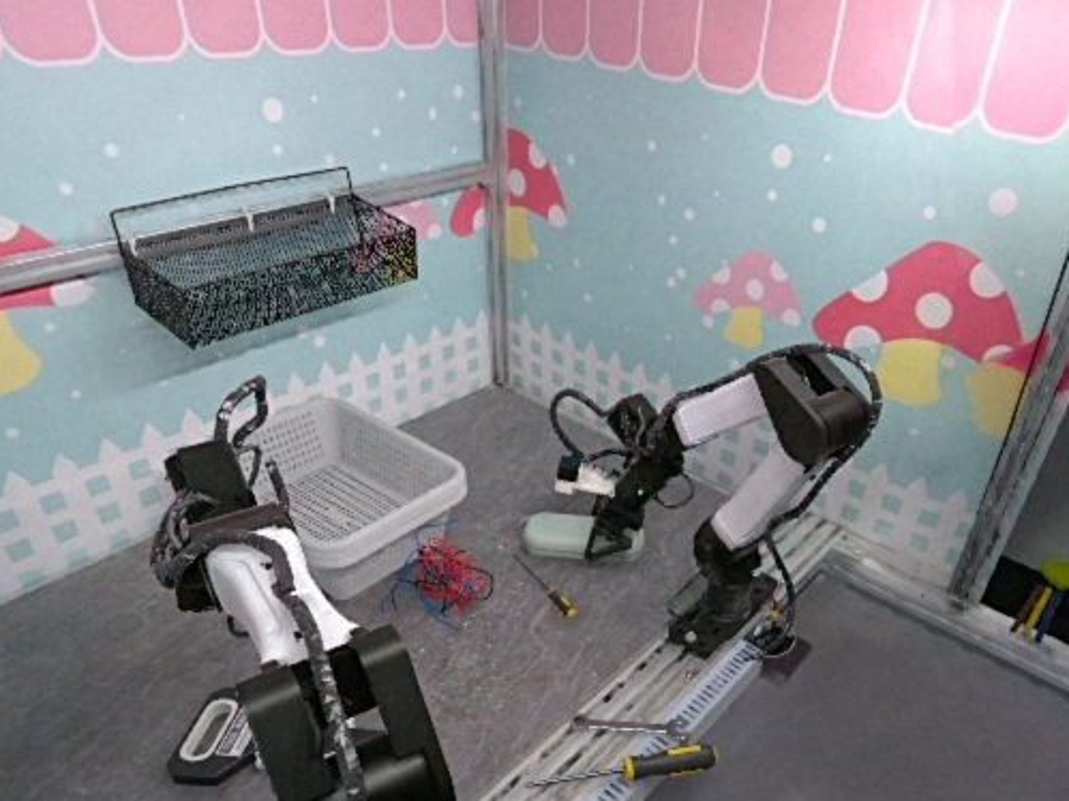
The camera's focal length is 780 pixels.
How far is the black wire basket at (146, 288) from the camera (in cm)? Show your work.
True size ≈ 37.5 cm
Edges: (130, 287), (383, 211)
Apparent size = √((383 − 130)² + (287 − 211)²) = 264 px
Distance from the camera = focal length × true size ÷ apparent size = 780 × 37.5 ÷ 264 = 110.8 cm
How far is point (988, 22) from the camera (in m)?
0.895
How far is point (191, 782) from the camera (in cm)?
86.4
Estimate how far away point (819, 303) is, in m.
1.179
